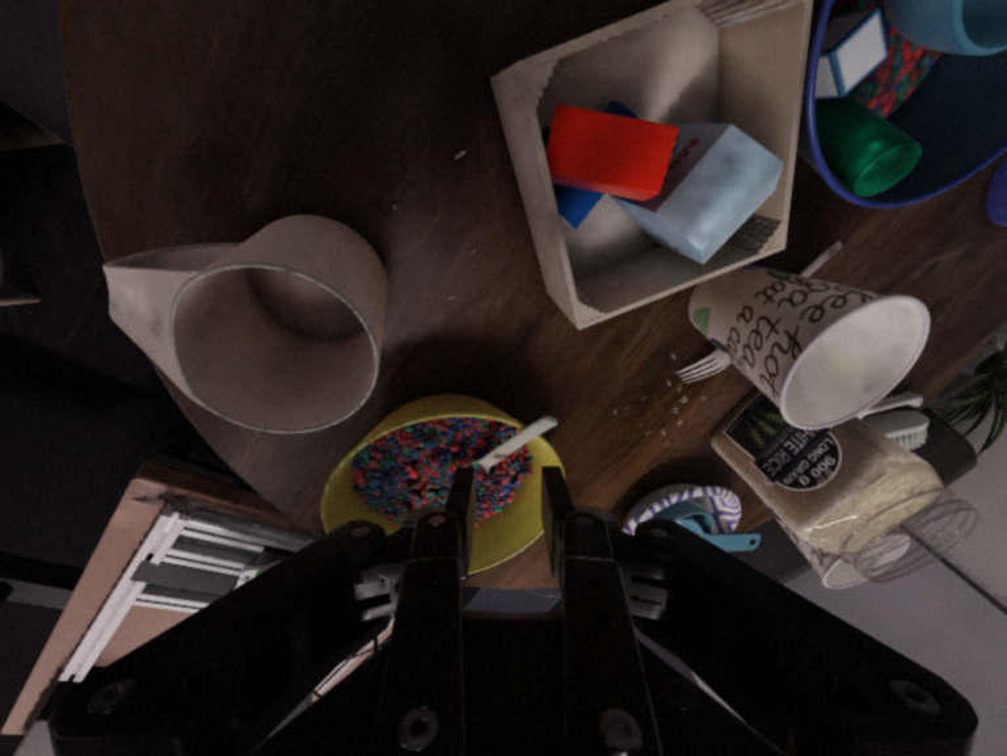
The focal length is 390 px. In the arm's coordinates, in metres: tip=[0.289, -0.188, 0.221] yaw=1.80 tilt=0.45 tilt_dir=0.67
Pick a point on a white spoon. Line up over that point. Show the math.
White spoon: pixel (502, 453)
Where the gripper would land: (462, 323)
Error right in the picture ~ 0.018 m
Error up in the picture ~ -0.078 m
Picture right, in the arm's axes = (cos(yaw), sin(yaw)) = (cos(1.80), sin(1.80)) = (-0.227, 0.974)
Picture up, in the arm's axes = (-sin(yaw), cos(yaw)) = (-0.974, -0.227)
Move = error right * picture right + error up * picture up = 0.018 * (-0.227, 0.974) + (-0.078) * (-0.974, -0.227) = (0.072, 0.035) m
New position = tip + move = (0.289, -0.188) + (0.072, 0.035) = (0.361, -0.153) m
Length of the move = sqrt(0.072**2 + 0.035**2) = 0.080 m
Lined up before moving (within 0.02 m)? 0.080 >= 0.02, so no
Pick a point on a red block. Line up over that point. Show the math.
Red block: pixel (582, 134)
Where the gripper would land: (462, 323)
Error right in the picture ~ 0.057 m
Error up in the picture ~ 0.116 m
Picture right, in the arm's axes = (cos(yaw), sin(yaw)) = (cos(1.80), sin(1.80)) = (-0.227, 0.974)
Picture up, in the arm's axes = (-sin(yaw), cos(yaw)) = (-0.974, -0.227)
Move = error right * picture right + error up * picture up = 0.057 * (-0.227, 0.974) + 0.116 * (-0.974, -0.227) = (-0.126, 0.029) m
New position = tip + move = (0.289, -0.188) + (-0.126, 0.029) = (0.163, -0.159) m
Length of the move = sqrt((-0.126)**2 + 0.029**2) = 0.129 m
Lined up before moving (within 0.02 m)? 0.129 >= 0.02, so no
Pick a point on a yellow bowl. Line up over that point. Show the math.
Yellow bowl: pixel (344, 496)
Where the gripper would land: (462, 323)
Error right in the picture ~ -0.098 m
Error up in the picture ~ -0.109 m
Picture right, in the arm's axes = (cos(yaw), sin(yaw)) = (cos(1.80), sin(1.80)) = (-0.227, 0.974)
Picture up, in the arm's axes = (-sin(yaw), cos(yaw)) = (-0.974, -0.227)
Move = error right * picture right + error up * picture up = -0.098 * (-0.227, 0.974) + (-0.109) * (-0.974, -0.227) = (0.128, -0.071) m
New position = tip + move = (0.289, -0.188) + (0.128, -0.071) = (0.417, -0.259) m
Length of the move = sqrt(0.128**2 + (-0.071)**2) = 0.146 m
Lined up before moving (within 0.02 m)? 0.146 >= 0.02, so no
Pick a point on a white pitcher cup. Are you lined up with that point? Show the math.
White pitcher cup: pixel (237, 306)
Where the gripper would land: (462, 323)
Error right in the picture ~ -0.124 m
Error up in the picture ~ 0.037 m
Picture right, in the arm's axes = (cos(yaw), sin(yaw)) = (cos(1.80), sin(1.80)) = (-0.227, 0.974)
Picture up, in the arm's axes = (-sin(yaw), cos(yaw)) = (-0.974, -0.227)
Move = error right * picture right + error up * picture up = -0.124 * (-0.227, 0.974) + 0.037 * (-0.974, -0.227) = (-0.008, -0.129) m
New position = tip + move = (0.289, -0.188) + (-0.008, -0.129) = (0.281, -0.317) m
Length of the move = sqrt((-0.008)**2 + (-0.129)**2) = 0.129 m
Lined up (within 0.02 m)? 0.129 >= 0.02, so no
